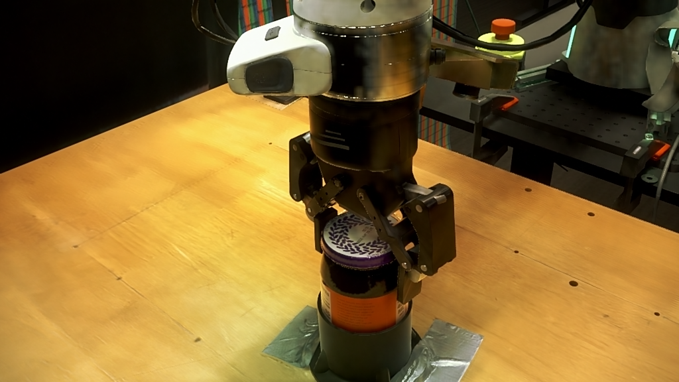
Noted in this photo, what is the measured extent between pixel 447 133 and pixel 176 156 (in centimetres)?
144.7

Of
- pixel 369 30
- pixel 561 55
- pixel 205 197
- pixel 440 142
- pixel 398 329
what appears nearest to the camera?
pixel 369 30

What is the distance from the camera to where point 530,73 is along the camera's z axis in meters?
1.05

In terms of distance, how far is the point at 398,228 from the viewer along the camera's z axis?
454 mm

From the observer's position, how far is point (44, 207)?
0.79 metres

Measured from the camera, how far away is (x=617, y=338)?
57.6 cm

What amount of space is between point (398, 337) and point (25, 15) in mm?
662

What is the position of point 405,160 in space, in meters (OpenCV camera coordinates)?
(0.044, -0.021, 0.432)

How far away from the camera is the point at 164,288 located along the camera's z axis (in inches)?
25.74

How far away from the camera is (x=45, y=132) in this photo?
91.4 centimetres

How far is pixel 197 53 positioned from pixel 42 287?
1.859 feet

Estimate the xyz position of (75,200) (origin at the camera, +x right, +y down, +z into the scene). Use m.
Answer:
(-0.329, 0.012, 0.801)

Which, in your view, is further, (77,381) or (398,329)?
(77,381)

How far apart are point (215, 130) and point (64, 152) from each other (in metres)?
0.21

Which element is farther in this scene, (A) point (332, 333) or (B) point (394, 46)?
(A) point (332, 333)

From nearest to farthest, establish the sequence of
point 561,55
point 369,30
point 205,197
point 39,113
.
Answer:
1. point 369,30
2. point 205,197
3. point 39,113
4. point 561,55

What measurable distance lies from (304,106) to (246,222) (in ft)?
1.04

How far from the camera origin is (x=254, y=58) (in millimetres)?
389

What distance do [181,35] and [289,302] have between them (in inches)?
23.94

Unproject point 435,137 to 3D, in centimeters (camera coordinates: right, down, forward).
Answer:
(32.2, -17.9, 215.2)

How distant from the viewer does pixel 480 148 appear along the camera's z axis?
1.00m

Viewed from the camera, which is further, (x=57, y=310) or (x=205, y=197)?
(x=205, y=197)

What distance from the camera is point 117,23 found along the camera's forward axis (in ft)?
3.07
